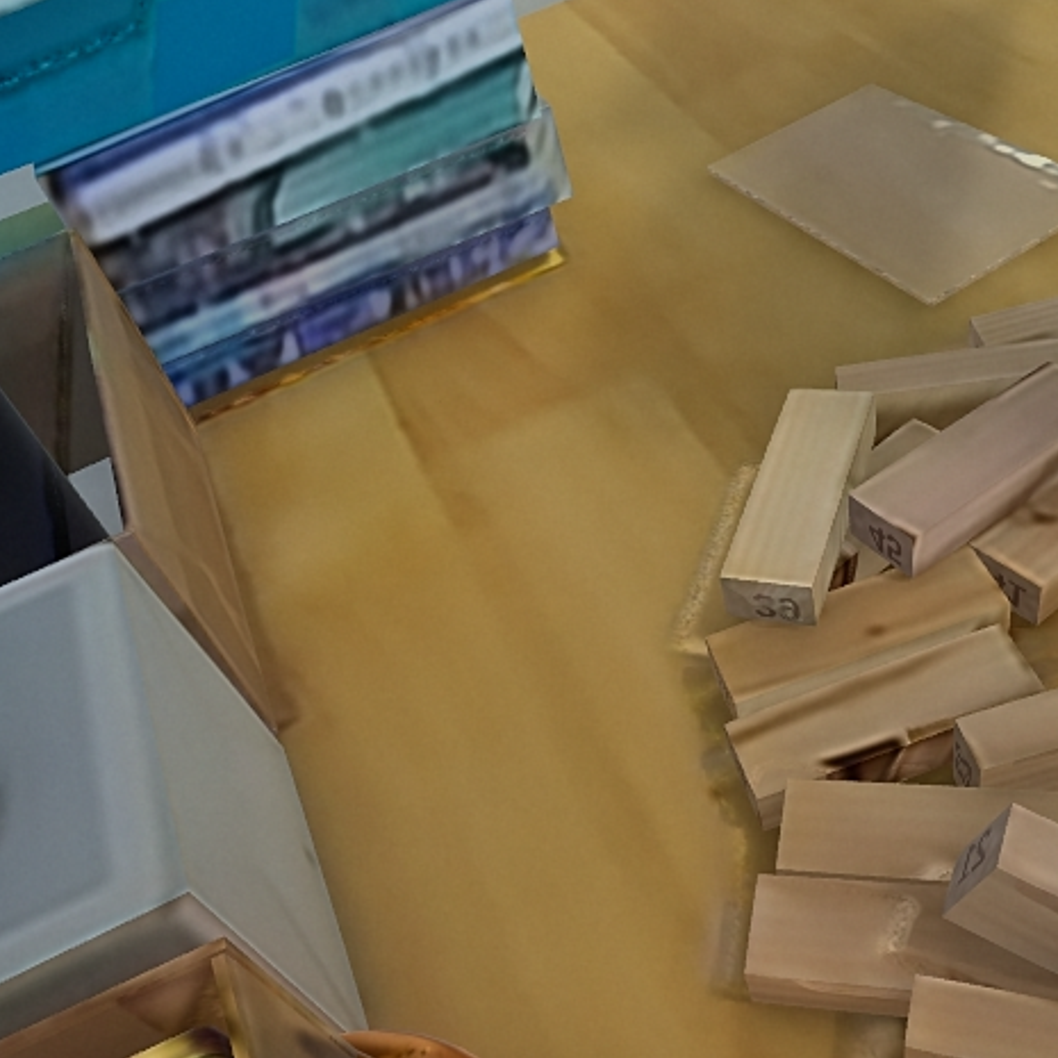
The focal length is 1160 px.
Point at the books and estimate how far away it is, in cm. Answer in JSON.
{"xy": [265, 149], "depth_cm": 33.5}
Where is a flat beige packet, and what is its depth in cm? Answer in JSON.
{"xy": [938, 201], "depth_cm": 37.9}
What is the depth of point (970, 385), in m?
0.295
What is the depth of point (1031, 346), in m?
0.297
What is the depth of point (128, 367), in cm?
31.4
